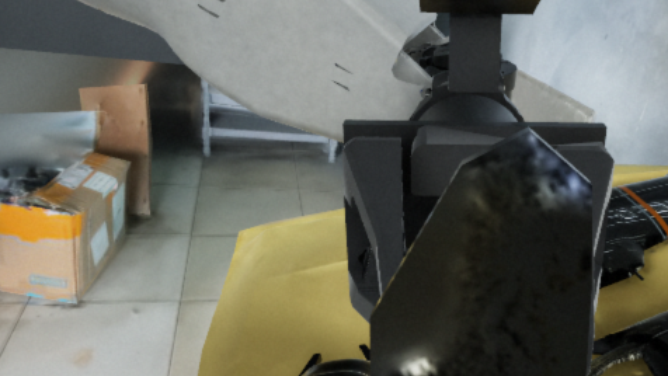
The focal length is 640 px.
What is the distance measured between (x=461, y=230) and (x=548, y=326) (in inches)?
0.68

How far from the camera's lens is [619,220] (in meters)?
0.50

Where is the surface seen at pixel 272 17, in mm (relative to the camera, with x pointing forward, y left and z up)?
(332, 28, 85)

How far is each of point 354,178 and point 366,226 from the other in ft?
0.06

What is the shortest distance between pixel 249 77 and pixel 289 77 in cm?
2.3

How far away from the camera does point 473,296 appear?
0.08 m

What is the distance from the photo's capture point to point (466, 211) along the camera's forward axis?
0.243ft

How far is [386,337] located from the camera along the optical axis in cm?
8.1

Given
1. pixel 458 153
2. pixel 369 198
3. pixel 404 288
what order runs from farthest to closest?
1. pixel 458 153
2. pixel 369 198
3. pixel 404 288

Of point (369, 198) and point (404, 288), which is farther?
point (369, 198)

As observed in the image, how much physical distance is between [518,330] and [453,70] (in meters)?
0.18

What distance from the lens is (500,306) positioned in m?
0.08

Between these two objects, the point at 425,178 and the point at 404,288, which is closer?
the point at 404,288

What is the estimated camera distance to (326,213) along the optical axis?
2.346 feet

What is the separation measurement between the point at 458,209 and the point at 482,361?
2.2 centimetres

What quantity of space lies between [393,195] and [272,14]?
0.545ft

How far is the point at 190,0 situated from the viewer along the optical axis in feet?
1.14

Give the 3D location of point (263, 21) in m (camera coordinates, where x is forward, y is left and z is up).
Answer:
(0.335, 0.033, 0.084)

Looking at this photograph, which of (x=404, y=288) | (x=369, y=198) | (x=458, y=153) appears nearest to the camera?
(x=404, y=288)

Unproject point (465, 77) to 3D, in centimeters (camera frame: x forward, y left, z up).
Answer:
(24.6, -5.2, 4.3)

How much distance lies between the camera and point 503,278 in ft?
0.25

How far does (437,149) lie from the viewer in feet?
0.73
